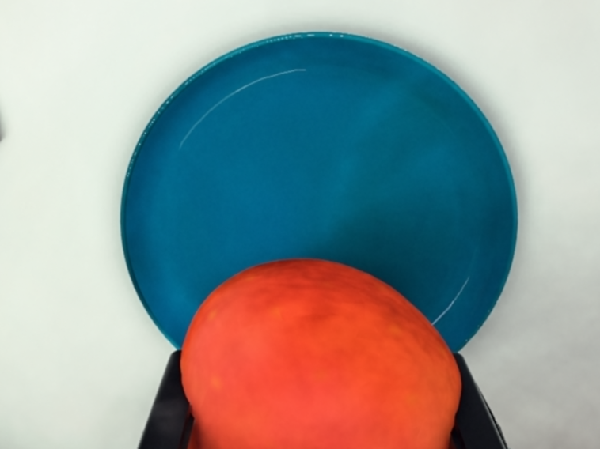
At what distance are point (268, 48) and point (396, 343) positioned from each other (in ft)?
0.229

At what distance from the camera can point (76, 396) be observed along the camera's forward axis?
6.29 inches

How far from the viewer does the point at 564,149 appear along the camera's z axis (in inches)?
4.95

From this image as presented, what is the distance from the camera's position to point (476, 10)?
0.374ft

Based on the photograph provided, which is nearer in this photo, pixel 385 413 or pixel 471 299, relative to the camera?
pixel 385 413

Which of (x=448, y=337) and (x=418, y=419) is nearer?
(x=418, y=419)

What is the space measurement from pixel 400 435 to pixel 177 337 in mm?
84

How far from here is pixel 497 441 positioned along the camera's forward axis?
6.6cm

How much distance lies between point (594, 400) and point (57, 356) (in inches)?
7.30

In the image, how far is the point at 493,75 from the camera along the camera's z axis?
0.120m

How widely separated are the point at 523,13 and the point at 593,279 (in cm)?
8.1

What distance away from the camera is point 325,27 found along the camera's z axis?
0.383 feet

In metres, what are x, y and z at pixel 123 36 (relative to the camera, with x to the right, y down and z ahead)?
(-0.043, -0.047, 0.118)

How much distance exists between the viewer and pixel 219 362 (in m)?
0.073

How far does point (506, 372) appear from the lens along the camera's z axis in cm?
15.2

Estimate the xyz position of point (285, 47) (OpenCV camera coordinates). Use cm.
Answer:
(-0.3, -3.9, 11.0)

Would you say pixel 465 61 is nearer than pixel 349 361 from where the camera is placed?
No

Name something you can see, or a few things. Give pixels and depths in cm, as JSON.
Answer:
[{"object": "reddish-orange toy", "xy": [311, 346], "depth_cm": 7.2}]
